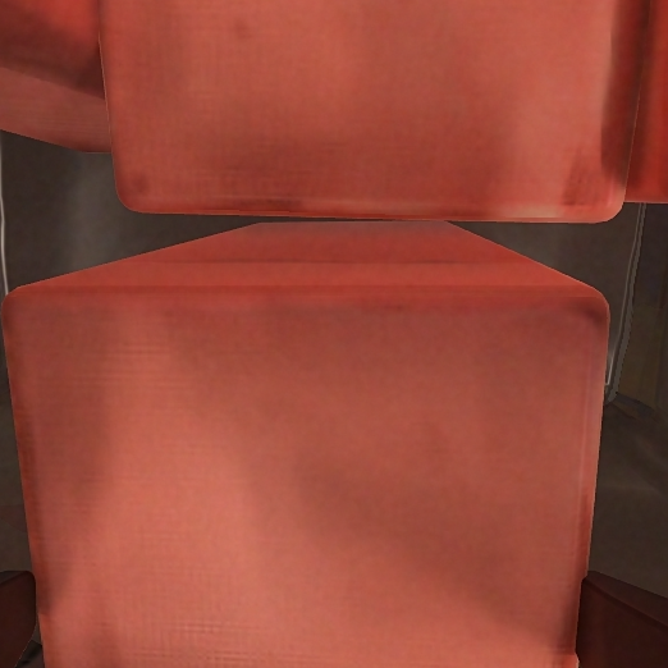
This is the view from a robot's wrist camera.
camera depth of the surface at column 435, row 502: 8.8 centimetres
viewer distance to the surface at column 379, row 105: 9.4 centimetres
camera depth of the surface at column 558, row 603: 9.0 centimetres
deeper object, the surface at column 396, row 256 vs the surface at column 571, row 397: the surface at column 396, row 256
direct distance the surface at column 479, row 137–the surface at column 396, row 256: 3.4 centimetres
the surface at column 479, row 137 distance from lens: 9.4 centimetres
